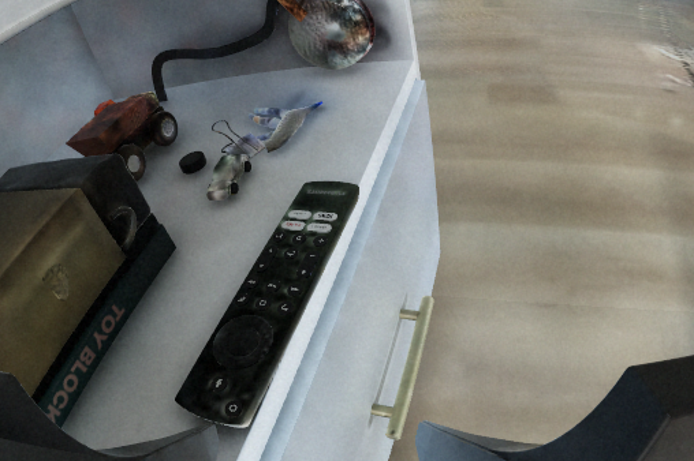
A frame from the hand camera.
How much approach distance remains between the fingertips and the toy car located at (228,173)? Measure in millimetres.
193
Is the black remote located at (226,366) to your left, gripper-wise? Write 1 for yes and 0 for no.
1
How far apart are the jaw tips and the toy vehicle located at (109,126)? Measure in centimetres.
30.1
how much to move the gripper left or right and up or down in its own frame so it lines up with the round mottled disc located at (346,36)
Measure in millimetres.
33 right, 133 up
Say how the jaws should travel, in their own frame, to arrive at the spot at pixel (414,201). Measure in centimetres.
9.6 right, 1.8 down, 27.8 forward
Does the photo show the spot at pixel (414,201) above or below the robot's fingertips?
above
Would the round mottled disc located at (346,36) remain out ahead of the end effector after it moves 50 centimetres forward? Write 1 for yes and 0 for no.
0
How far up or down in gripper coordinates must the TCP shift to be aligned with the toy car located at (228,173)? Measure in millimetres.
37 up
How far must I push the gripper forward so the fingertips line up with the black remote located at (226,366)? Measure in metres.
0.038
